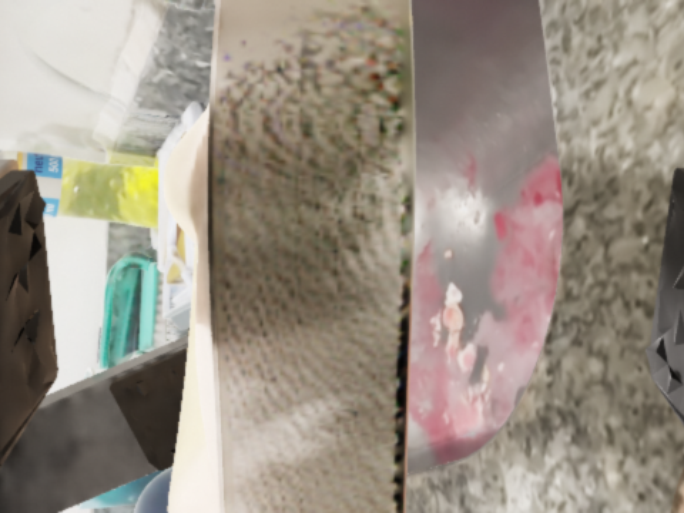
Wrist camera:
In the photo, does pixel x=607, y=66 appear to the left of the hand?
no

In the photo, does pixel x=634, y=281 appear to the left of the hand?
no

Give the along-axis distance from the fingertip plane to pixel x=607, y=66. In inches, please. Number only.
9.6

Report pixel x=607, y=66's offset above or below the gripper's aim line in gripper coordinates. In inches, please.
0.5 down

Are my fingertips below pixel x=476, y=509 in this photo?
no

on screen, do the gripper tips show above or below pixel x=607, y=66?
below

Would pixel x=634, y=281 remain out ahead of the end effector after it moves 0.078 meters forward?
yes

